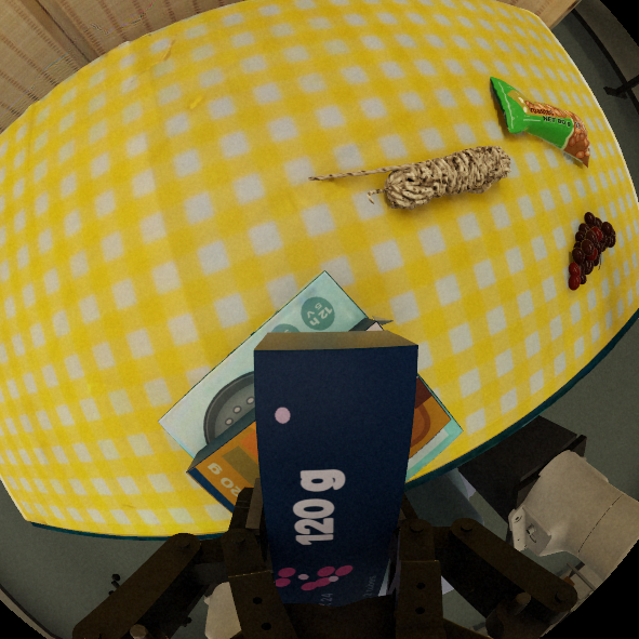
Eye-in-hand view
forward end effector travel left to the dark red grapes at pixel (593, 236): 13 centimetres.
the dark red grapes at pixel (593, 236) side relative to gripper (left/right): Right.
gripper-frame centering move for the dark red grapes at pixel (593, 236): Right: 39 centimetres / up: 17 centimetres.
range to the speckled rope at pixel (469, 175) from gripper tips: 30 centimetres.
